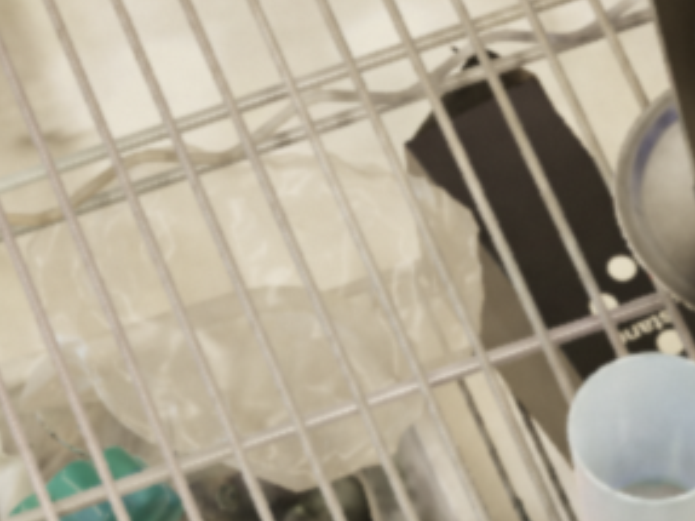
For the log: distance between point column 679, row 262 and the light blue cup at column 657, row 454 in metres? About 0.06 m
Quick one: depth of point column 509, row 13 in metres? About 1.60 m
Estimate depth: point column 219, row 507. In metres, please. About 2.15 m
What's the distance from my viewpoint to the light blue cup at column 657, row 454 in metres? About 1.50 m
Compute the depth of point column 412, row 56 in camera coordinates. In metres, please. About 1.59 m
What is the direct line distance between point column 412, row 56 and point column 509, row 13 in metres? About 0.03 m
